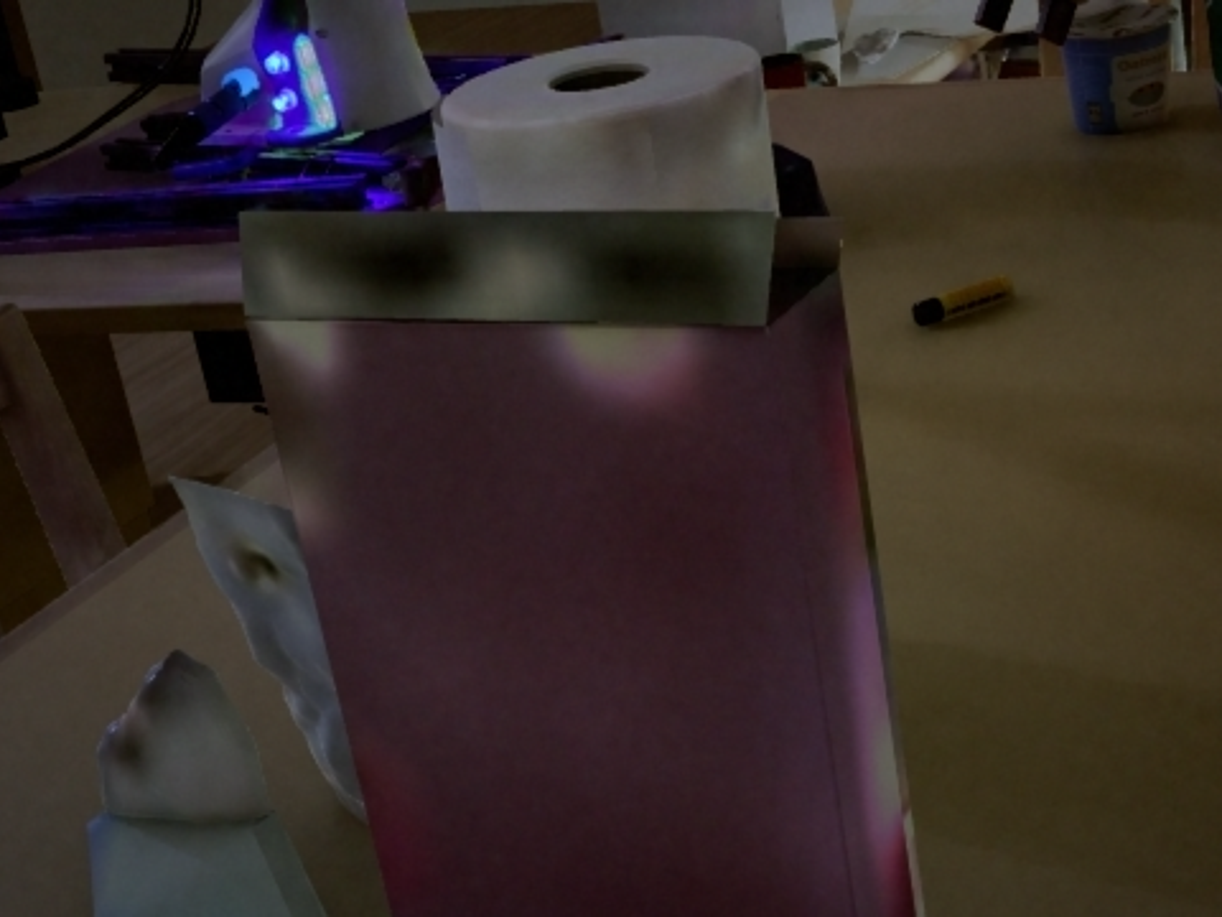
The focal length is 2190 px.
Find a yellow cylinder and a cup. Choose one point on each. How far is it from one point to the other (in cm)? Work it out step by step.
Yellow cylinder: at (961, 296), depth ≈ 138.5 cm
Cup: at (1118, 85), depth ≈ 168.0 cm
Gap in the image plane ≈ 25.1 cm
Depth gap = 168.0 − 138.5 = 29.5 cm
Straight-line distance = √(gap in the image plane² + depth gap²) = √(25.1² + 29.5²) = 38.7 cm
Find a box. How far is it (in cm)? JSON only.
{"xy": [622, 424], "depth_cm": 65.3}
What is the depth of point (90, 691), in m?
1.11
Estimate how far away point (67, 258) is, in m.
1.72
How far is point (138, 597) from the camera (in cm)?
120.6
